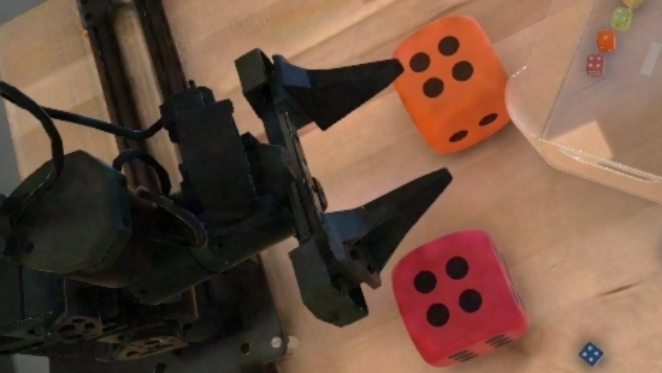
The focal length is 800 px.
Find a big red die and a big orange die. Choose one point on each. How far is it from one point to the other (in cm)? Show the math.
Big red die: at (467, 278), depth ≈ 56.9 cm
Big orange die: at (455, 64), depth ≈ 61.4 cm
Difference in the image plane ≈ 15.9 cm
Depth difference = 61.4 − 56.9 = 4.5 cm
Straight-line distance = √(difference in the image plane² + depth difference²) = √(15.9² + 4.5²) = 16.5 cm
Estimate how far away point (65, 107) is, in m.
0.808
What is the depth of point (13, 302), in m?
0.494
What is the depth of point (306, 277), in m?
0.427
